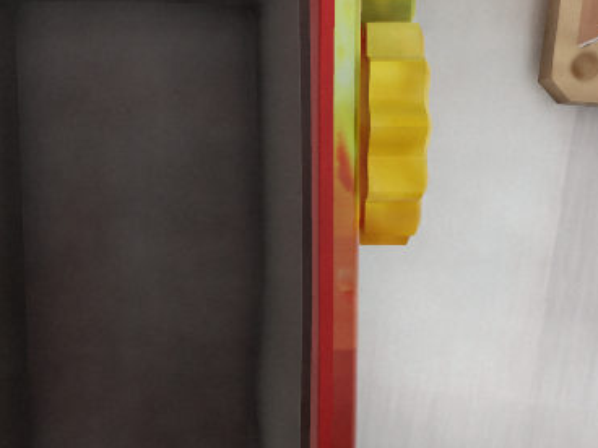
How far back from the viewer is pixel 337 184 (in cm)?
10.7

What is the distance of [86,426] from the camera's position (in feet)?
0.696

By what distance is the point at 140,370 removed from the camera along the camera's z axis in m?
0.211

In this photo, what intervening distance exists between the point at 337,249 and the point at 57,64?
0.135 metres

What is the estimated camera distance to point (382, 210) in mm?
111

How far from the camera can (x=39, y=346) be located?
21.0 cm

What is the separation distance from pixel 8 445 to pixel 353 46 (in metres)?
0.166

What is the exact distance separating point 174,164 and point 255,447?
91 mm

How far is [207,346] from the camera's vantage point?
0.210m

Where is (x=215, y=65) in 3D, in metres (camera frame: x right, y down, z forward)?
(-0.025, -0.047, 0.204)

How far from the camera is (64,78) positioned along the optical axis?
0.670 ft

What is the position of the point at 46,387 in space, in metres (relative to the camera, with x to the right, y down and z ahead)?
(-0.080, 0.052, 0.211)

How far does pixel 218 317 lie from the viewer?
0.688 ft

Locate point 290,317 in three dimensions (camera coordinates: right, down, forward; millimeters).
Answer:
(-2, 23, 167)

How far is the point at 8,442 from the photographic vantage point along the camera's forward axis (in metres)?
0.202
